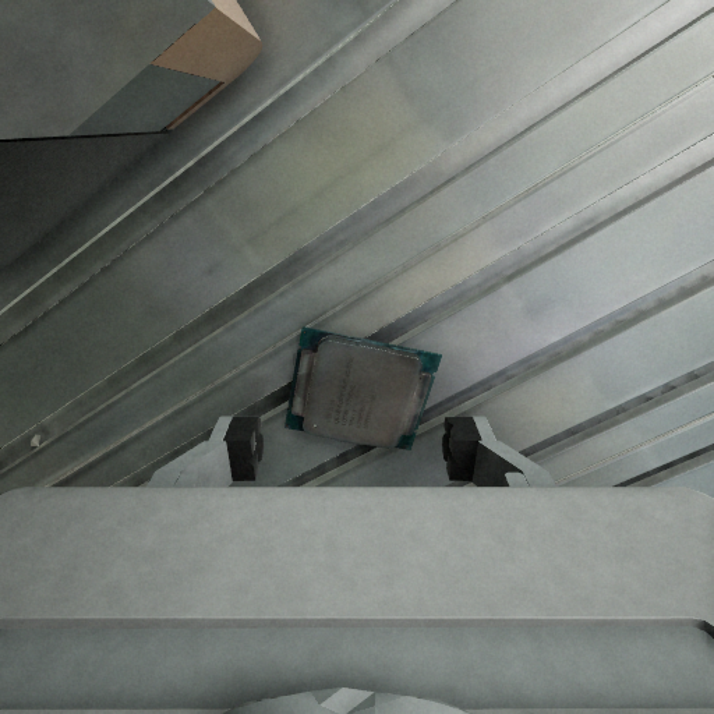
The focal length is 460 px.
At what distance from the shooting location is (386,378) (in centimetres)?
17.1

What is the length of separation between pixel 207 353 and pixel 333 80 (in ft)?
0.334

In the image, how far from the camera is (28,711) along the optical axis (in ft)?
0.250

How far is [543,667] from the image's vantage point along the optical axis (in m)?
0.085

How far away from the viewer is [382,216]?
157 millimetres

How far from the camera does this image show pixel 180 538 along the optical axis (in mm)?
107

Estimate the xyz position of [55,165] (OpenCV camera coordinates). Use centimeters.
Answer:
(-6.5, -4.1, 9.8)

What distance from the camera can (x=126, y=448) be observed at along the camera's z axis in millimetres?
193

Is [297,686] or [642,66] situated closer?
[297,686]

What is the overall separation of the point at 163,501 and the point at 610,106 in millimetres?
167

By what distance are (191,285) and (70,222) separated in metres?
0.042

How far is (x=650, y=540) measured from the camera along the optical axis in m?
0.107

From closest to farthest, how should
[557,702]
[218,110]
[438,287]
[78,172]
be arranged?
[557,702] → [78,172] → [218,110] → [438,287]

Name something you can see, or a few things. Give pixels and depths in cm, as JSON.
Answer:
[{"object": "cpu", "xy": [367, 395], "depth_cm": 17.4}]

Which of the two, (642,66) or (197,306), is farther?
(197,306)

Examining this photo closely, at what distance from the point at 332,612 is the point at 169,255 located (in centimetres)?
12.2

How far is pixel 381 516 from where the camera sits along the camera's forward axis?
11.3cm

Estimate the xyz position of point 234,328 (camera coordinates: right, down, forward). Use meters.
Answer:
(-0.045, -0.010, 0.168)
